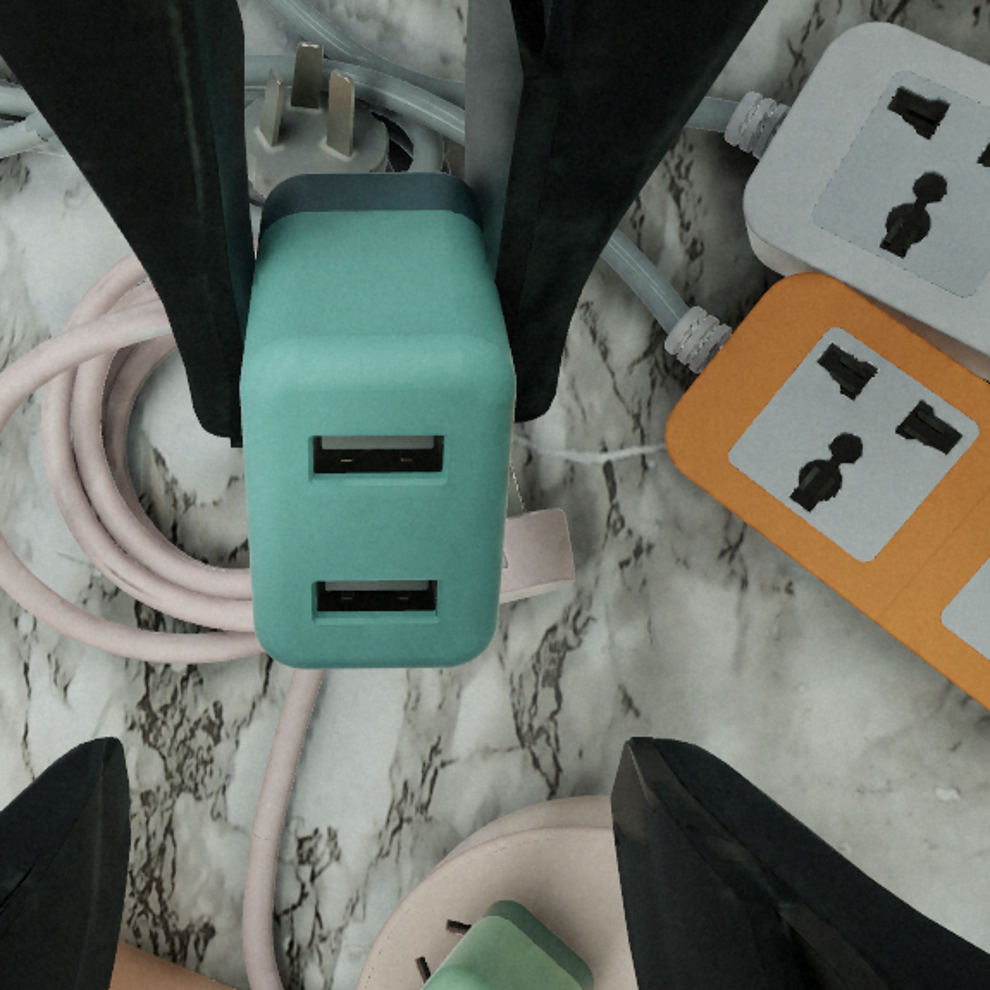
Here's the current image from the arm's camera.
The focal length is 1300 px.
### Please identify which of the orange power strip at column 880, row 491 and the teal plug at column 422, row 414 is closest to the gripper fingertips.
The teal plug.

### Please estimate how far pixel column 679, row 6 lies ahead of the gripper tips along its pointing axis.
0.045m.

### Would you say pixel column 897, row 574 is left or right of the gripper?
Right.

